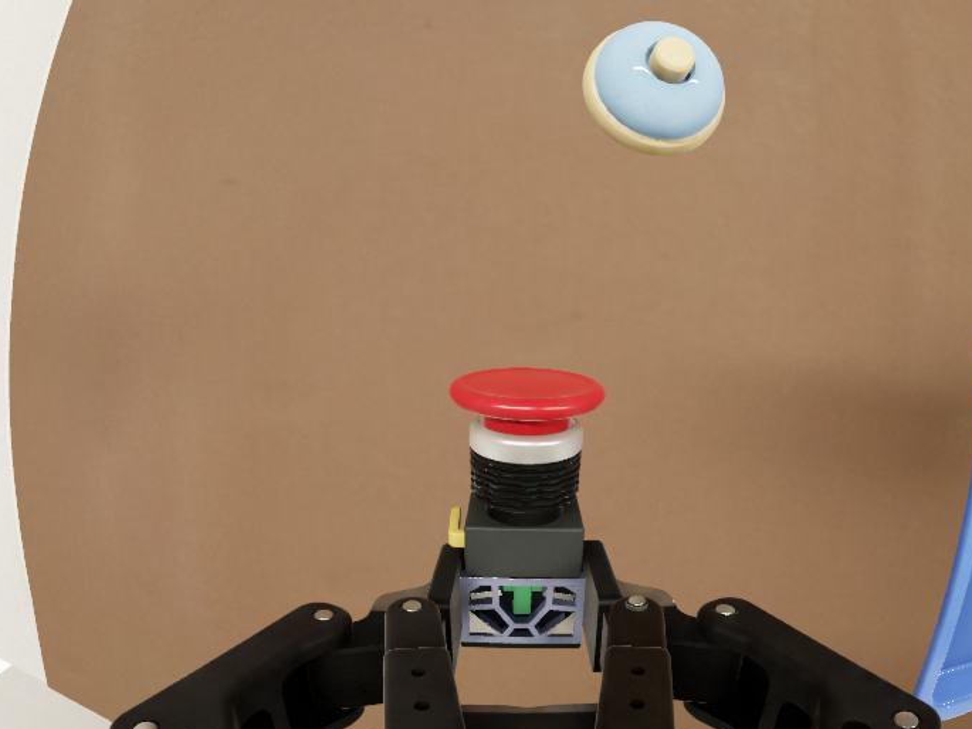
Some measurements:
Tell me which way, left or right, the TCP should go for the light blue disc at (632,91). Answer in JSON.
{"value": "right"}
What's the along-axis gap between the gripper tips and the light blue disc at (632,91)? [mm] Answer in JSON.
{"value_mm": 72}
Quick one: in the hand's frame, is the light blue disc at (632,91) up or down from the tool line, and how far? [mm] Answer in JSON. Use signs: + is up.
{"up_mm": 171}
